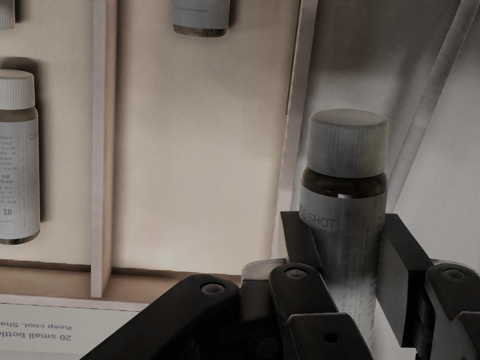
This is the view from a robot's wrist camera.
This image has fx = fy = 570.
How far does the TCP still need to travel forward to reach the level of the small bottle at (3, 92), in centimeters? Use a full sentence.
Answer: Only counting the approach direction, the small bottle at (3, 92) is forward of the fingertip plane by 8.8 cm.
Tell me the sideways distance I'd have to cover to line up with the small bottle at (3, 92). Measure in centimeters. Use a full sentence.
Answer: To line the gripper up with the small bottle at (3, 92), it needs to move 12.7 cm left.
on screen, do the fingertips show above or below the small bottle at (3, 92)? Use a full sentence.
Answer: The fingertips appear below the small bottle at (3, 92) in the photo.
